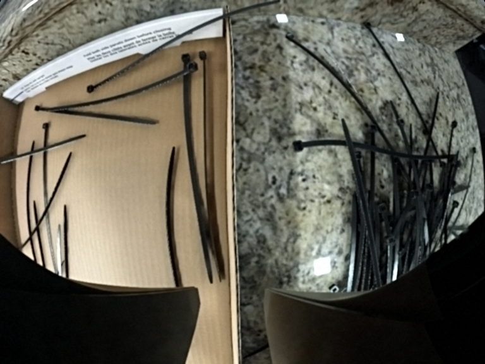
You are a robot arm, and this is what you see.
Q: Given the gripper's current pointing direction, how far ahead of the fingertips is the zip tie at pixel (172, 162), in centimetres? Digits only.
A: 9.0
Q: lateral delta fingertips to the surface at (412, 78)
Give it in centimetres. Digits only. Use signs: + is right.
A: +20.2
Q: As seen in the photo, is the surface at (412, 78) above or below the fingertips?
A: Above
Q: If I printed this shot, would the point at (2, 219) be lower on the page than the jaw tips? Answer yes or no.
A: No
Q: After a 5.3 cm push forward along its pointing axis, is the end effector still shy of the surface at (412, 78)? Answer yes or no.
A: Yes
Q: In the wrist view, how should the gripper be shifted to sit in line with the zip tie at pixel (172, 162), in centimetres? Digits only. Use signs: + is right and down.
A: -5.1, -4.4
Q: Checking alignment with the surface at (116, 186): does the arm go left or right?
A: left
